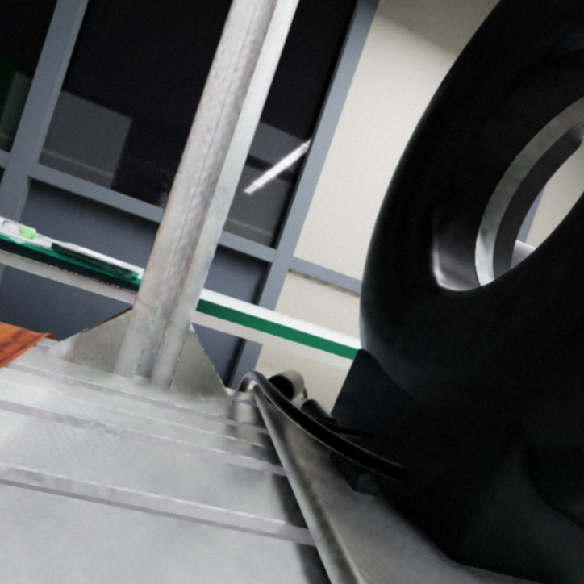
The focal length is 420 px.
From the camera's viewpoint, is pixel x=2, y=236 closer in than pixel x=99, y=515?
No.
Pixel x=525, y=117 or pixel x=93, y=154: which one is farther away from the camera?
Pixel x=93, y=154.
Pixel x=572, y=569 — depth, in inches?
4.9 inches.
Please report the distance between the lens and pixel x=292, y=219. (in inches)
75.9 inches.
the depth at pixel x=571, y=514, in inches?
4.7 inches.
